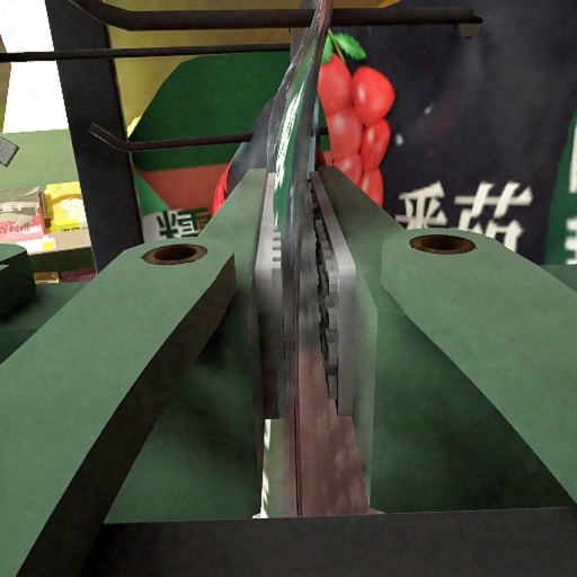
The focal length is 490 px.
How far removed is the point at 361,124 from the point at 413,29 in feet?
0.137

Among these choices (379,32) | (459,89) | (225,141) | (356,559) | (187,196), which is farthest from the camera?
(187,196)

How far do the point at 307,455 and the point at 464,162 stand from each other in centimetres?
9.9

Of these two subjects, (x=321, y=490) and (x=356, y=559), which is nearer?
(x=356, y=559)

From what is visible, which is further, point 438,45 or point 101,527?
point 438,45

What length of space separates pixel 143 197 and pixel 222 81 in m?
0.103

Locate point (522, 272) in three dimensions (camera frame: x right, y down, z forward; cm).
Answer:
(1.9, -0.1, 3.9)

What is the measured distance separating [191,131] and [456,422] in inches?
13.63

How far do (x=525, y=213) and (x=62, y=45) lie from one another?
0.964ft

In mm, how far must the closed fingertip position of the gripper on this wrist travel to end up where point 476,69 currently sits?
70

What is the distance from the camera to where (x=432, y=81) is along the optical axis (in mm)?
160

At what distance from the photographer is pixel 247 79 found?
36.4 centimetres

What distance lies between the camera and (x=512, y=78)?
13.0 cm

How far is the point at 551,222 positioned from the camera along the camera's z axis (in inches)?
4.31

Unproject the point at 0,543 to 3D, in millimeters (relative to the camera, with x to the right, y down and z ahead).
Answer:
(-10, 9, 17)

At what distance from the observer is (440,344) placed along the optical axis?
36 millimetres

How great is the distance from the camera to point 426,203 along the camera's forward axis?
15.0 centimetres

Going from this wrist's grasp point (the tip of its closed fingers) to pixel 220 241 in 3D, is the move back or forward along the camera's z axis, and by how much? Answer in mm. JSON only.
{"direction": "back", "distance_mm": 72}

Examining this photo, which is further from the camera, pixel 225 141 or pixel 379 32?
pixel 225 141

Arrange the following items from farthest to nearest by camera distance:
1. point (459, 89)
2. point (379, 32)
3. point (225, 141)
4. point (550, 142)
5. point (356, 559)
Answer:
point (225, 141), point (379, 32), point (459, 89), point (550, 142), point (356, 559)

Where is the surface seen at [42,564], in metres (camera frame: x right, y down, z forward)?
(-0.009, 0.010, 0.018)

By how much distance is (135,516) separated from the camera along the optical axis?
0.051m

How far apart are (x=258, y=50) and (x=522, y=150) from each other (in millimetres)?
189

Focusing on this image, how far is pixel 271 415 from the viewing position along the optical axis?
65 millimetres

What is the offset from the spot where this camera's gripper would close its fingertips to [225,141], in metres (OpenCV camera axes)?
(-0.036, -0.064, 0.149)

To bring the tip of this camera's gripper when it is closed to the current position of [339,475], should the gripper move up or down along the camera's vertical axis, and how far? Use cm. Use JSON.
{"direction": "down", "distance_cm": 5.1}

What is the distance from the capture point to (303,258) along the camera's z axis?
7.5cm
